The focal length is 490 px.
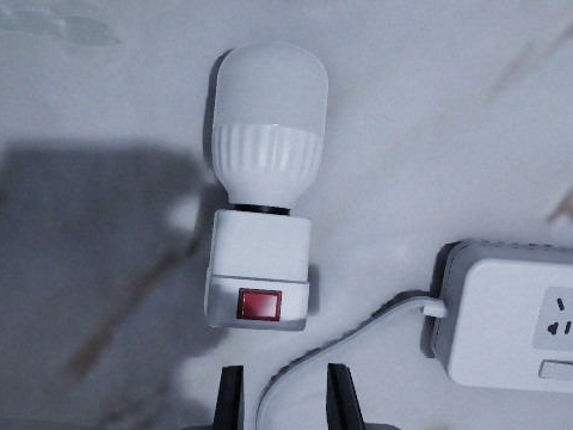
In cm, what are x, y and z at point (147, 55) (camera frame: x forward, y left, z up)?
(23.8, 6.8, 7.8)

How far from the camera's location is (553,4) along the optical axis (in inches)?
9.37

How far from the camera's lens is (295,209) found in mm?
262

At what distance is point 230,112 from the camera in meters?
0.199

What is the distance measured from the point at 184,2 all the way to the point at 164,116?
5.5cm

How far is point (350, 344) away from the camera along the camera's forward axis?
0.936 ft

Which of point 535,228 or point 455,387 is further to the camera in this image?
point 455,387

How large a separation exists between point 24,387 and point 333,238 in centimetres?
20.4

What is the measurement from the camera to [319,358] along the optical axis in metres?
0.280

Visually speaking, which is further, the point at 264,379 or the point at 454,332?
the point at 264,379

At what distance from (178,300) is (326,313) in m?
0.084

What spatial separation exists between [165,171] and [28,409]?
172 millimetres

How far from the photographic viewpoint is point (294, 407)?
296mm

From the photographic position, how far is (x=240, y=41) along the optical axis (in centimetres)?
23.7

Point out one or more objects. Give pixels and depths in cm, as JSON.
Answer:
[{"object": "power strip cable", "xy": [328, 351], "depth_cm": 28.0}, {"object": "white plug-in light", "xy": [267, 278], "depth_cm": 19.9}]

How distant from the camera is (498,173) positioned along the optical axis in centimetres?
26.0

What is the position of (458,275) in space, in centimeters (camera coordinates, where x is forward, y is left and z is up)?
(25.1, -8.7, -3.1)
